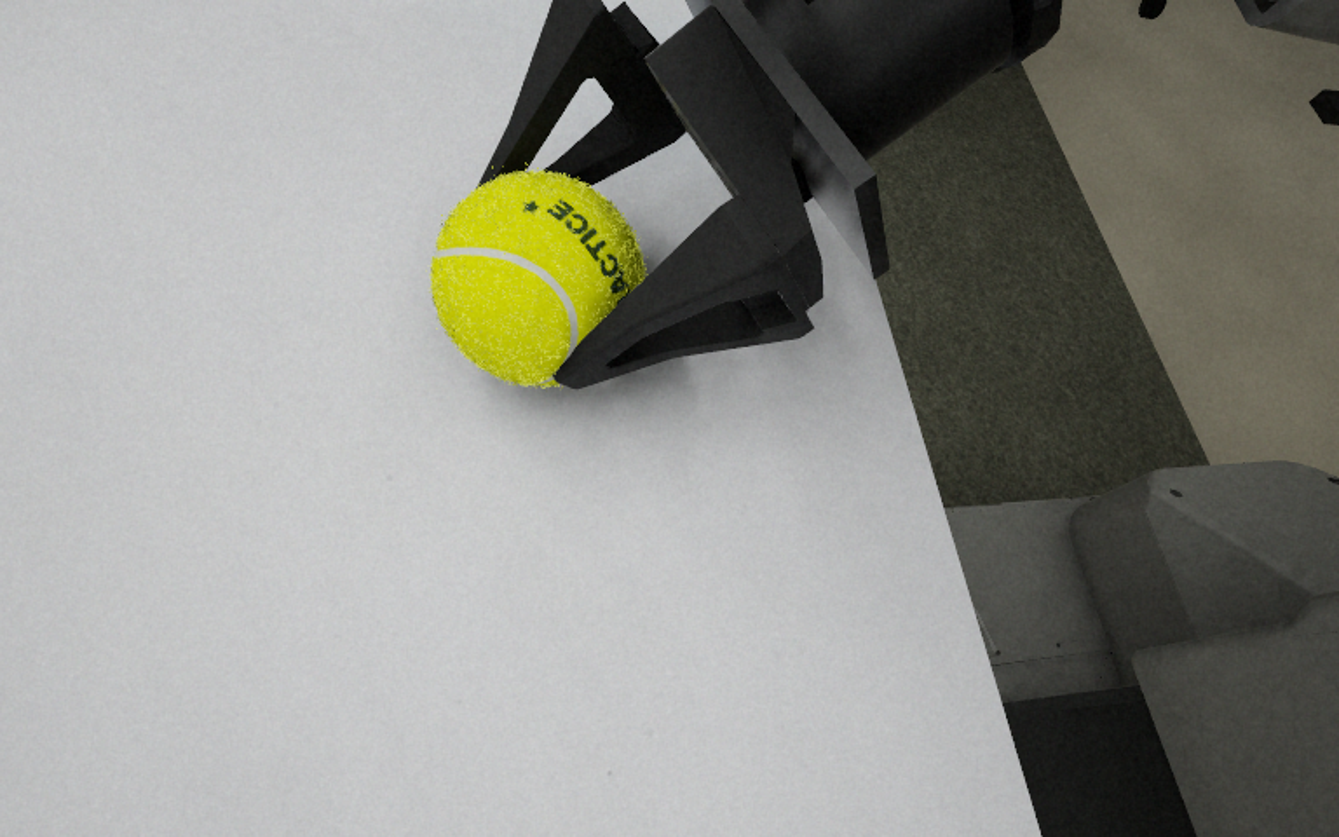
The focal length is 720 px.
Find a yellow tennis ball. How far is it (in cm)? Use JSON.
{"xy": [520, 314], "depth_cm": 19.8}
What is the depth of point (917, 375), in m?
1.116
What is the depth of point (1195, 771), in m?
0.431
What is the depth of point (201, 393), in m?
0.227
